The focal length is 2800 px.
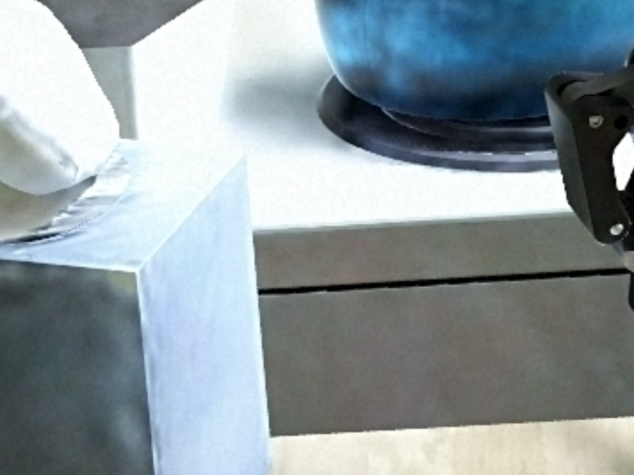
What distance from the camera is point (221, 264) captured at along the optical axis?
1020 mm

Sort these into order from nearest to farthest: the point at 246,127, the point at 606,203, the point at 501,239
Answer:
the point at 606,203
the point at 501,239
the point at 246,127

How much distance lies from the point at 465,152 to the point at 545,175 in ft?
0.15

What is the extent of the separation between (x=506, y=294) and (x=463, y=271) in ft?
0.08

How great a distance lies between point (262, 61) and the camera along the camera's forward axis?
1.52m

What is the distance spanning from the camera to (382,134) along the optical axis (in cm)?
139.1

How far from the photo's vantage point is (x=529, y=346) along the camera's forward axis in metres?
1.33

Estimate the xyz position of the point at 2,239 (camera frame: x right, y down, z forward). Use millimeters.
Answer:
(-109, 1, 974)

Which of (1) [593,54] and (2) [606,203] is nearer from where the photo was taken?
(2) [606,203]

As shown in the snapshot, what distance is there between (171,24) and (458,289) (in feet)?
0.81

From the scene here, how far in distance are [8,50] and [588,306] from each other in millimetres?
425

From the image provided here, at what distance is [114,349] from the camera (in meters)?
0.96

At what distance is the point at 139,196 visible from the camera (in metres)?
1.00

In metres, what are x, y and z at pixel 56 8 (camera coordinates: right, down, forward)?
(-0.117, -0.103, 1.264)

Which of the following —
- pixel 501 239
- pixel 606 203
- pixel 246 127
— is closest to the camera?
pixel 606 203

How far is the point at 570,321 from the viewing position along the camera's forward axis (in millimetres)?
1322

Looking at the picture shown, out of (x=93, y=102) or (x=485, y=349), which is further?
(x=485, y=349)

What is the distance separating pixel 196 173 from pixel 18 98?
3.18 inches

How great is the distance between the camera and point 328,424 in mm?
1347

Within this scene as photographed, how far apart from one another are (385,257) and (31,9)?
13.06 inches

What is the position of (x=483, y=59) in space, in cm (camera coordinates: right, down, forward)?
(8.0, -8.6, 134.9)

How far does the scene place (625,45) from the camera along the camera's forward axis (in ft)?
4.48

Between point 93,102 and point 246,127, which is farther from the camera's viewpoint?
point 246,127
